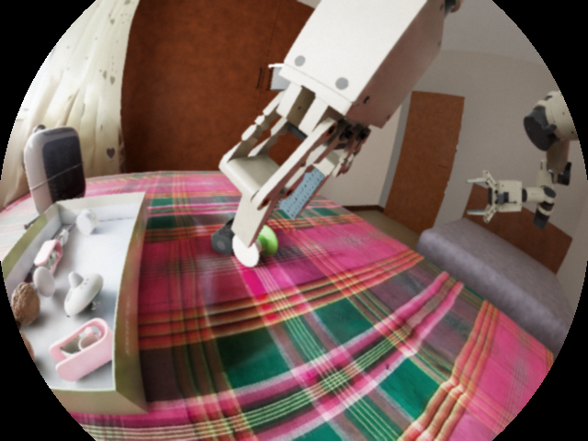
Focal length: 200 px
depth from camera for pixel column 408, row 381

9.3 centimeters

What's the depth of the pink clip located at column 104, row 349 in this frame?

6.2 centimeters

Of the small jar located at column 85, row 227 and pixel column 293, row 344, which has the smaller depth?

pixel column 293, row 344

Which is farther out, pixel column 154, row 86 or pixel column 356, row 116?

pixel column 154, row 86

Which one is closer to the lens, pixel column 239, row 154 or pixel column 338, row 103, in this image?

pixel column 338, row 103

